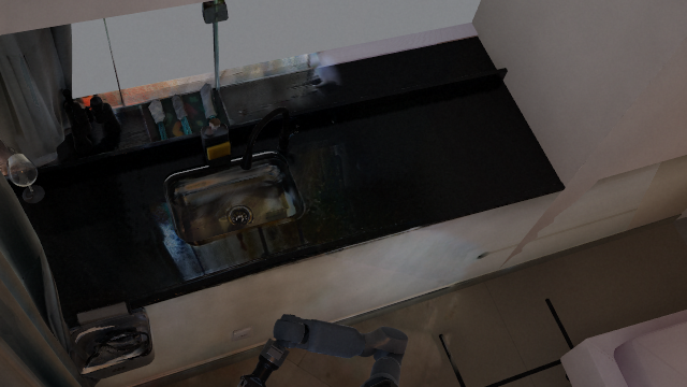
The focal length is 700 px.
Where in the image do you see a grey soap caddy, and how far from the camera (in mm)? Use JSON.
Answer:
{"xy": [221, 134], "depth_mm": 2491}

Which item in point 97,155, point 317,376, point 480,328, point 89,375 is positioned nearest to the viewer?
point 89,375

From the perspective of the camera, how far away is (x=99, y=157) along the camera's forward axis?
244.9 cm

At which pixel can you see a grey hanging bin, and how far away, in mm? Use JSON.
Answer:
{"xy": [108, 352], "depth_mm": 2238}

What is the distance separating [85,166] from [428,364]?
1.78 metres

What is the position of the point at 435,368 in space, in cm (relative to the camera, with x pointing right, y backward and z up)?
(42.9, -325.0, -81.4)

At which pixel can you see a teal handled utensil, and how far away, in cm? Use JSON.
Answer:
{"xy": [156, 112], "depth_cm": 262.6}

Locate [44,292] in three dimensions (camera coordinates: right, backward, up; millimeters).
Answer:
(-792, -1843, -263)

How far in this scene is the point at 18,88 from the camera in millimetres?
2159

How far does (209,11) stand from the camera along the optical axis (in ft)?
7.65

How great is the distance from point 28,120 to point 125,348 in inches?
31.90

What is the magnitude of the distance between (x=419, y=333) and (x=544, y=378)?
0.63m

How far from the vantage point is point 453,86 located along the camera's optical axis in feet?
9.43

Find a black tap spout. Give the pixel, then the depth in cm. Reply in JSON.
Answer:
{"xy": [272, 114], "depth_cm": 232.8}

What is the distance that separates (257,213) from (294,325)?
682mm

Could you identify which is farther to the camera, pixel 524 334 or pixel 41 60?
pixel 524 334

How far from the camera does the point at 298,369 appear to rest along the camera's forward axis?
3160mm

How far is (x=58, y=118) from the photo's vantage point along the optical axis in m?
2.39

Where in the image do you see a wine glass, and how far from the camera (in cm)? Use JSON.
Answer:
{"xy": [16, 165], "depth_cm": 230.9}

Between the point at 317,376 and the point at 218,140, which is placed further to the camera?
the point at 317,376

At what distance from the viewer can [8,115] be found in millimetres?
2222

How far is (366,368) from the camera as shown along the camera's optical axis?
10.517 feet
